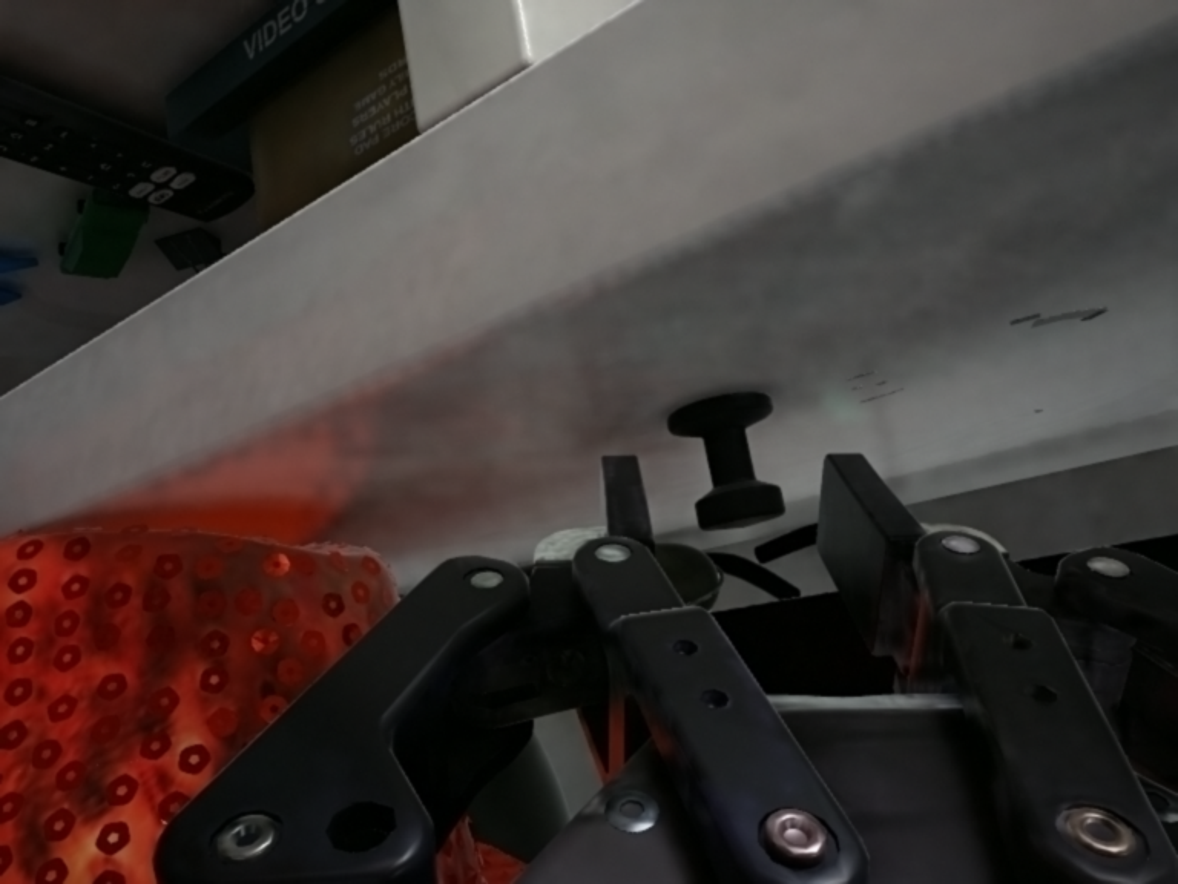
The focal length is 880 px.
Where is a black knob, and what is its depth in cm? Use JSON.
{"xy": [718, 418], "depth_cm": 15.5}
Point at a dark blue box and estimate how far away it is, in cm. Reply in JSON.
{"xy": [299, 28], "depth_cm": 30.5}
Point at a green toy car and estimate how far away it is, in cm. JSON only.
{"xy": [108, 226], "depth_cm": 41.8}
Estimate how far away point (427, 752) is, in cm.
10.2
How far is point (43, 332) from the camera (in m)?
0.544
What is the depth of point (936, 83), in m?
0.077
